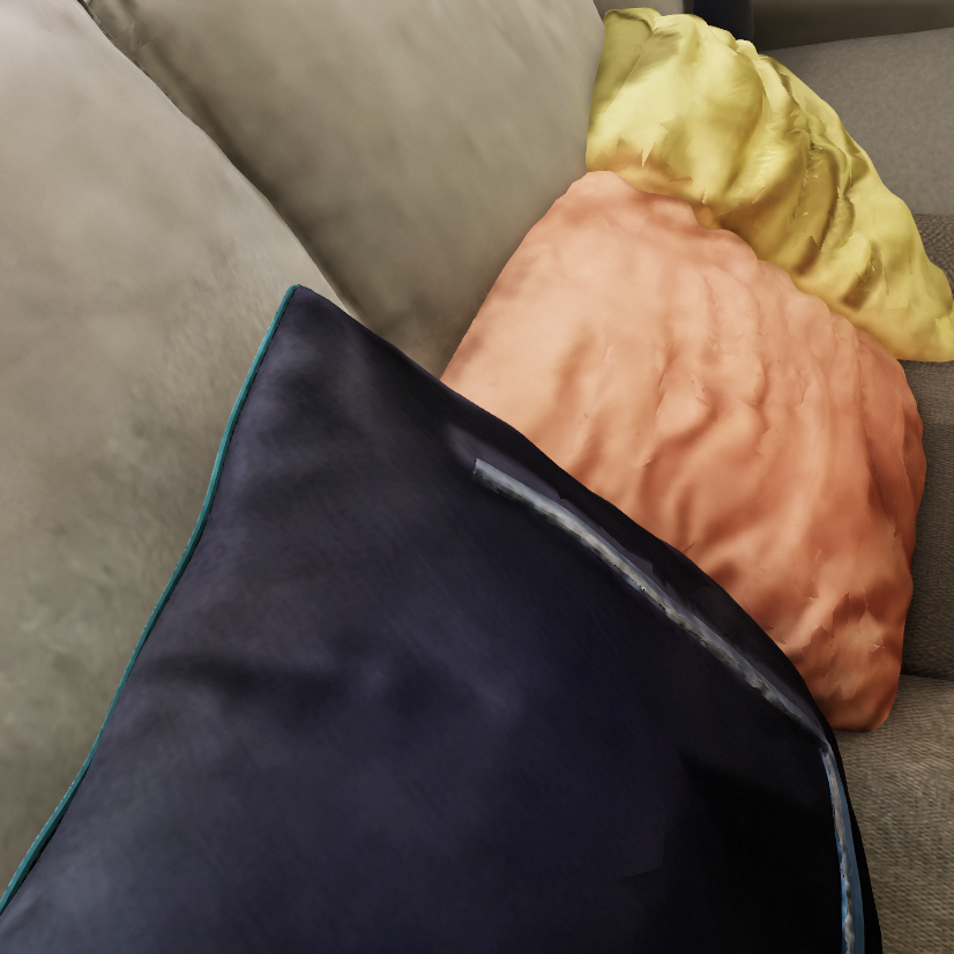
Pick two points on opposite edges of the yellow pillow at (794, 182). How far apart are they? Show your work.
Actual size ≈ 35.8 cm
Edges: (598, 63), (944, 274)
Apparent size = sqrt((944 - 598)^2 + (274 - 63)^2) = 405 px
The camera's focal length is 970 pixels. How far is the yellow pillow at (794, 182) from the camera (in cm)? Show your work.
Distance = focal length * actual size / apparent size = 970 * 35.8 / 405 = 85.7 cm
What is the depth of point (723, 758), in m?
0.388
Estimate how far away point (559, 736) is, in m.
0.323
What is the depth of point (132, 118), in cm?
48.9
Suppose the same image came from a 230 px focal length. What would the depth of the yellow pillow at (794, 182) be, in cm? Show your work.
Distance = focal length * actual size / apparent size = 230 * 35.8 / 405 = 20.3 cm
